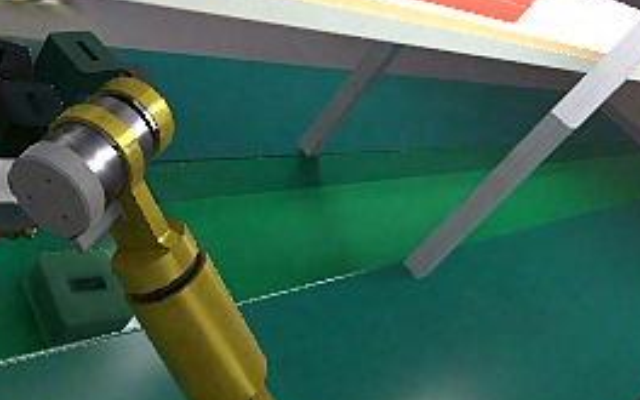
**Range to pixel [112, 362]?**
Close to 2.9 ft.

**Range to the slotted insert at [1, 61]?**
Close to 3.7 ft.

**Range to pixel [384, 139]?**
Close to 6.3 ft.

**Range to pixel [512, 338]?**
Close to 5.0 ft.

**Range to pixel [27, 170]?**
Close to 1.4 ft.

